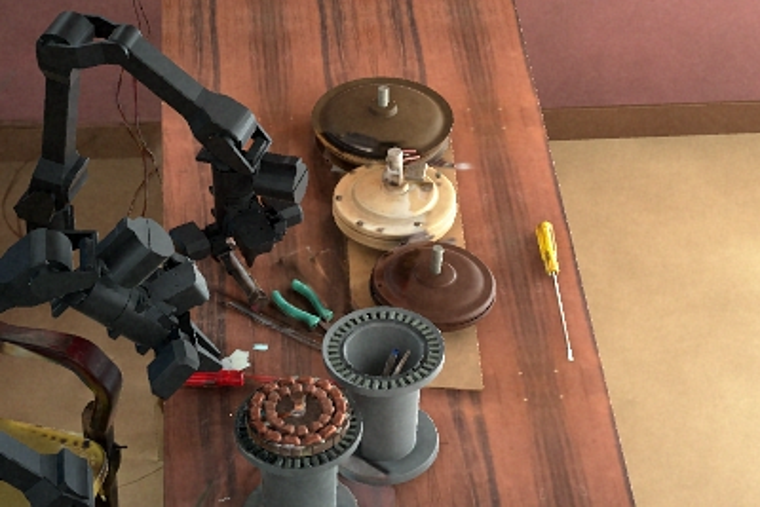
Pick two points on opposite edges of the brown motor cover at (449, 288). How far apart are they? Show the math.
True span: about 17.9 cm
Endpoints: (378, 261), (491, 305)
Span in the image = sqrt((491 - 378)^2 + (305 - 261)^2) = 121 px
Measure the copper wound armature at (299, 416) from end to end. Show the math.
True span: about 12.6 cm
Endpoints: (245, 416), (349, 416)
Span in the image = 349 - 245 = 104 px
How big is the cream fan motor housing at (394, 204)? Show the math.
True span: about 18.2 cm
Endpoints: (344, 234), (444, 176)
Span in the image = sqrt((444 - 344)^2 + (234 - 176)^2) = 116 px
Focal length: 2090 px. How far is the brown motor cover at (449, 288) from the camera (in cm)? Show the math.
Distance = focal length * true span / span in the image = 2090 * 17.9 / 121 = 309.2 cm
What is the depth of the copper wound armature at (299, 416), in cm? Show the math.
Distance = focal length * true span / span in the image = 2090 * 12.6 / 104 = 253.2 cm
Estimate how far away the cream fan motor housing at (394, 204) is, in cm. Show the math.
Distance = focal length * true span / span in the image = 2090 * 18.2 / 116 = 327.9 cm
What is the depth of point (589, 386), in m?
2.905
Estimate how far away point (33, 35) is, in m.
4.230
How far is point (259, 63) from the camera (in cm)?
345.0
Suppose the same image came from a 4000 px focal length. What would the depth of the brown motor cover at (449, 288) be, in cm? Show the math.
Distance = focal length * true span / span in the image = 4000 * 17.9 / 121 = 591.7 cm
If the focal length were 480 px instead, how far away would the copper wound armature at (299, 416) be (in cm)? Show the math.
Distance = focal length * true span / span in the image = 480 * 12.6 / 104 = 58.2 cm
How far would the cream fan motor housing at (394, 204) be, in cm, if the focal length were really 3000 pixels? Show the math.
Distance = focal length * true span / span in the image = 3000 * 18.2 / 116 = 470.7 cm
